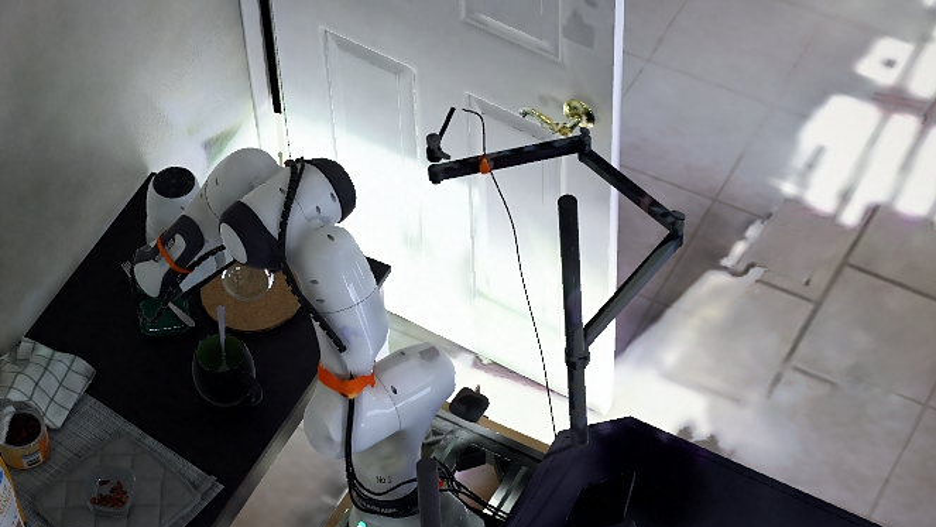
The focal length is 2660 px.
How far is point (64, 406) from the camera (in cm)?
454.5
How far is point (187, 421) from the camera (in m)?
4.54
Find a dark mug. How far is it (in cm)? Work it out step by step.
Location: (204, 366)
Edge pixels: (212, 333), (233, 405)
Size in the image = sqrt((233 - 212)^2 + (405 - 333)^2) = 75 px
True size: about 12.7 cm
Depth = focal length * true size / size in the image = 2660 * 12.7 / 75 = 450.4 cm
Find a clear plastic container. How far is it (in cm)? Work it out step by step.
Location: (91, 482)
Edge pixels: (84, 481), (134, 497)
Size in the image = sqrt((134 - 84)^2 + (497 - 481)^2) = 52 px
True size: about 9.0 cm
Depth = focal length * true size / size in the image = 2660 * 9.0 / 52 = 460.4 cm
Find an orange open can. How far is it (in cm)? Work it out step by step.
Location: (9, 454)
Edge pixels: (25, 408), (25, 468)
Size in the image = 468 - 408 = 60 px
True size: about 10.1 cm
Depth = focal length * true size / size in the image = 2660 * 10.1 / 60 = 447.8 cm
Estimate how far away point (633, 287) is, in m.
4.23
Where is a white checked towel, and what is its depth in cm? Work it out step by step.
Location: (58, 379)
Edge pixels: (3, 356), (77, 400)
Size in the image = sqrt((77 - 3)^2 + (400 - 356)^2) = 86 px
True size: about 15.0 cm
Depth = focal length * true size / size in the image = 2660 * 15.0 / 86 = 464.0 cm
